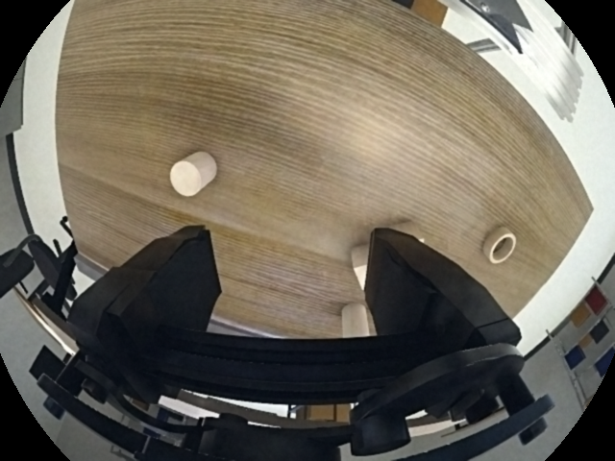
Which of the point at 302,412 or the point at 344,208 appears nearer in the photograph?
the point at 344,208

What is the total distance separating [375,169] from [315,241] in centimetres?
8.5

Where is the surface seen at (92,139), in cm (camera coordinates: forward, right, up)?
(16.0, -24.1, 10.2)

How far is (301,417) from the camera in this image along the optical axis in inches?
50.86

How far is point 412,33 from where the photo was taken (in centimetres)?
11.1

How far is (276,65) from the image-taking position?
134 millimetres

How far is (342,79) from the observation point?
13.8 cm

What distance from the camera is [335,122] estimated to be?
156 mm

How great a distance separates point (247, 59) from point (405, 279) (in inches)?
6.88

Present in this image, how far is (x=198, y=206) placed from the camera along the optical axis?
0.656 feet

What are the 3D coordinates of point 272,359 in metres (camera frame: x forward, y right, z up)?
(0.037, -0.006, -0.024)

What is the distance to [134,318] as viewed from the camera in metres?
0.031

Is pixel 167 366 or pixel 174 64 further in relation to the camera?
pixel 174 64

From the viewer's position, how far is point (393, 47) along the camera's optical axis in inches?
4.72

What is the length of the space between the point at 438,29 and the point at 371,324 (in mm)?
329

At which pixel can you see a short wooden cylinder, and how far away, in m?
(187,176), 0.151 m

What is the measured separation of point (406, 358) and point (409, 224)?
0.583 ft

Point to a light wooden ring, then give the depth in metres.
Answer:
(499, 232), 0.185 metres

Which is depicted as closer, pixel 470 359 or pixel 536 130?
pixel 470 359
